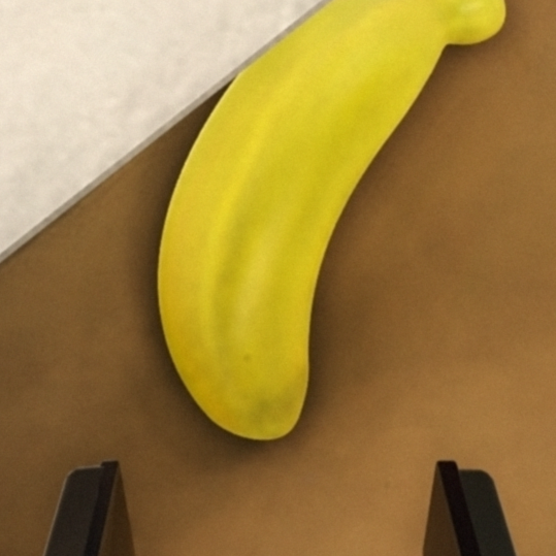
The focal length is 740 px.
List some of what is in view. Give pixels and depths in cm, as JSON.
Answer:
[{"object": "yellow banana", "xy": [265, 263], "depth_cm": 11.9}]

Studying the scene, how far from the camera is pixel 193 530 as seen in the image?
0.492ft

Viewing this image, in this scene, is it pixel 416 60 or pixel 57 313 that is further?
pixel 57 313

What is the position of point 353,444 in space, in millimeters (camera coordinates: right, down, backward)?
(15, 34, -153)

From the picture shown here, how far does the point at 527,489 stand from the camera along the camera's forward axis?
0.514ft

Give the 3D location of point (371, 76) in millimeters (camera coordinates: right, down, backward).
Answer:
(15, -33, -121)

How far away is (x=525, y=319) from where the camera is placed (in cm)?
15.6

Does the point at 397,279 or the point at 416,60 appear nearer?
the point at 416,60

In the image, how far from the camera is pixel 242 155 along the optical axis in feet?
0.388

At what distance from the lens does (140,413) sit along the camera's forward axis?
0.149m

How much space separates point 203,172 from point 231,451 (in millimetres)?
59

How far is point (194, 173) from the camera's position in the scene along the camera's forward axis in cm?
12.5

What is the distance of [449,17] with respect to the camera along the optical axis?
0.441ft

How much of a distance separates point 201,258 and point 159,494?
56 millimetres

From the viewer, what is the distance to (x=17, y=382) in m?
0.147

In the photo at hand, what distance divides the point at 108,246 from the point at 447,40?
76mm

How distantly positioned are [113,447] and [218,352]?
1.59 inches
